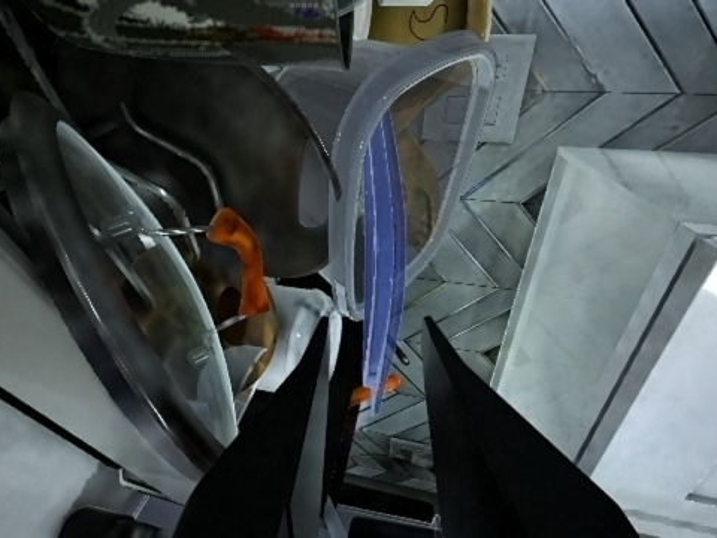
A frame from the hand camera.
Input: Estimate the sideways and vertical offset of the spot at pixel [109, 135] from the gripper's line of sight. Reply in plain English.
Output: In the wrist camera view, aligning the jaws with the spot at pixel [109, 135] takes a move of 0.130 metres to the left and 0.065 metres up.
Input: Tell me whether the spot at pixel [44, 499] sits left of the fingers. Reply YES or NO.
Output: YES
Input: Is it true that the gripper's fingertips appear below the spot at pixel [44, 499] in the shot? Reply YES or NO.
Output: NO.
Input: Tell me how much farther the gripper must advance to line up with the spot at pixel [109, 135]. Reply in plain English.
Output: Measured along the approach axis, the fingertips are short of the spot at pixel [109, 135] by 0.073 metres.
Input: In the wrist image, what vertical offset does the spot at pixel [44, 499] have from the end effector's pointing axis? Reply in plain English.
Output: In the gripper frame, the vertical correction needed to align with the spot at pixel [44, 499] is 0.137 metres down.
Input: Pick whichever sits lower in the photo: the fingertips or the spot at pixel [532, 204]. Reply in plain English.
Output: The fingertips are lower in the photo.
